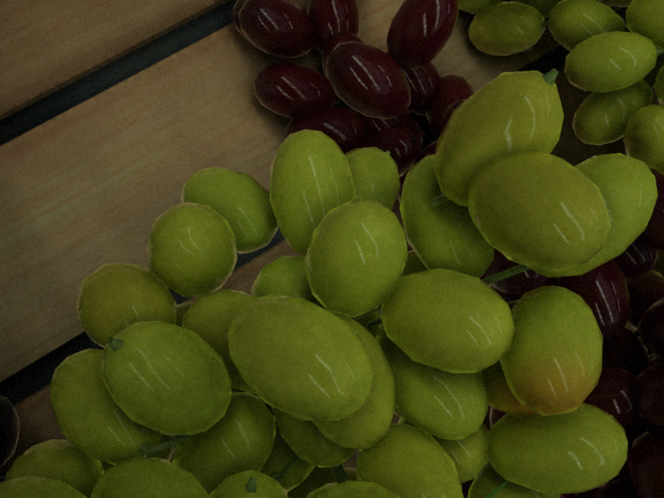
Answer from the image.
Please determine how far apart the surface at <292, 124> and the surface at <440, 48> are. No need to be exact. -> 6 centimetres.
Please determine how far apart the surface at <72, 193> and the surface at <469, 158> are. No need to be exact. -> 17 centimetres.
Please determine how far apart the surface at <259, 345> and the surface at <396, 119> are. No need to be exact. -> 15 centimetres.
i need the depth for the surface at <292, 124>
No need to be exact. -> 26 centimetres.
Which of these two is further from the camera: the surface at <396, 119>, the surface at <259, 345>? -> The surface at <396, 119>.
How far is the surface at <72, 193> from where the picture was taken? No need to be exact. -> 26 centimetres.
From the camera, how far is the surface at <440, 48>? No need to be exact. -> 23 centimetres.
